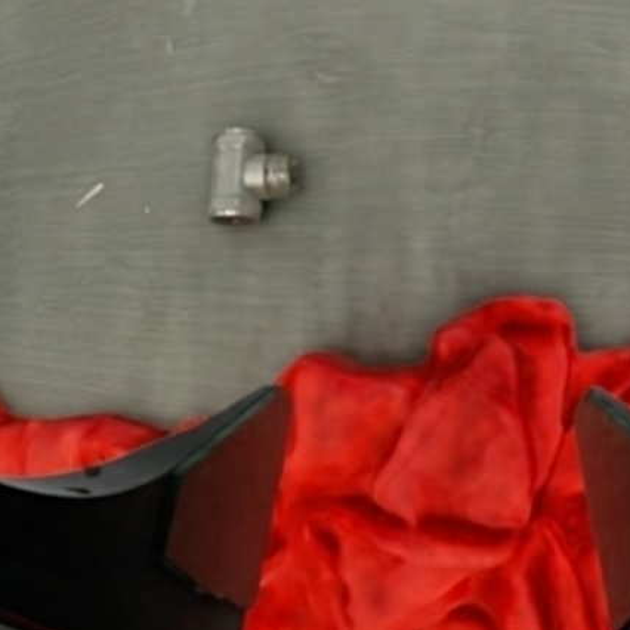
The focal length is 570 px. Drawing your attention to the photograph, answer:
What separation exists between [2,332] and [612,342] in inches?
13.53

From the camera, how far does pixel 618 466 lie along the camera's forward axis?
101 millimetres

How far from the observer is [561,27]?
238 mm

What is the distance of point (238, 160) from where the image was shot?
10.06 inches

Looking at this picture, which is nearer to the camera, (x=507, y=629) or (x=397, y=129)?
(x=507, y=629)

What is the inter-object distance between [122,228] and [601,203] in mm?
246

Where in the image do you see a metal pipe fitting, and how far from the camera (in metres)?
(232,185), 0.255 metres

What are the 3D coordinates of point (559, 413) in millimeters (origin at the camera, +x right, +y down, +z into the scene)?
(96, 40, 209)

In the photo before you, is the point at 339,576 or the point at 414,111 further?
the point at 414,111

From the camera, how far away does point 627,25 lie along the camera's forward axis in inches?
8.96

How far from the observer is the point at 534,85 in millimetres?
240

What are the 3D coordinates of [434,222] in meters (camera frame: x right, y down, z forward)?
(0.053, -0.042, 0.250)

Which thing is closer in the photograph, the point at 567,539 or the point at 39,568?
the point at 39,568

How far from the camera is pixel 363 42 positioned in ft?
0.88

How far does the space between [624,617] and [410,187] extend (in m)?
0.20

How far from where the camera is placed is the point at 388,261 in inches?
10.06

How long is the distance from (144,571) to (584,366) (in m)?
0.19

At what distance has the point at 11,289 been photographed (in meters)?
0.33
